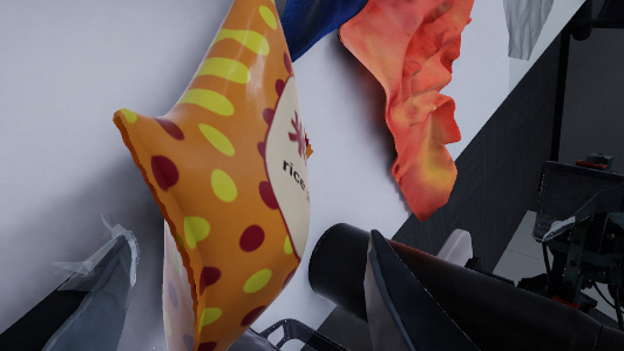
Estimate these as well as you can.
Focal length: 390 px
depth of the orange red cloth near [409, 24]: 30 cm.
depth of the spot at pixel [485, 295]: 24 cm.
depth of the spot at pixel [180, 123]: 12 cm.
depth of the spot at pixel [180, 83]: 20 cm.
